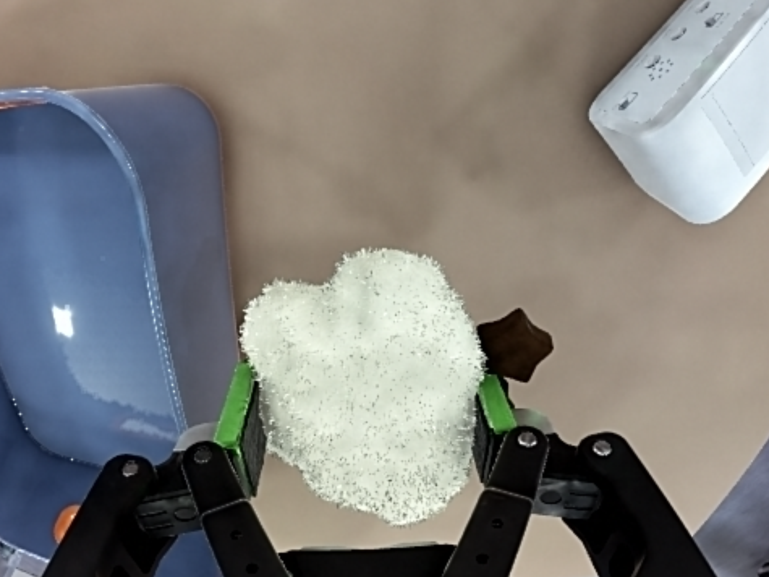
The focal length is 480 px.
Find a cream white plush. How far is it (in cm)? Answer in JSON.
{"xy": [405, 397], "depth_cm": 11.8}
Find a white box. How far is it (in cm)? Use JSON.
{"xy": [690, 109], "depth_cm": 12.6}
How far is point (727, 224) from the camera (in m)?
0.208
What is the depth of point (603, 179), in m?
0.205
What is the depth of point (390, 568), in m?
0.083
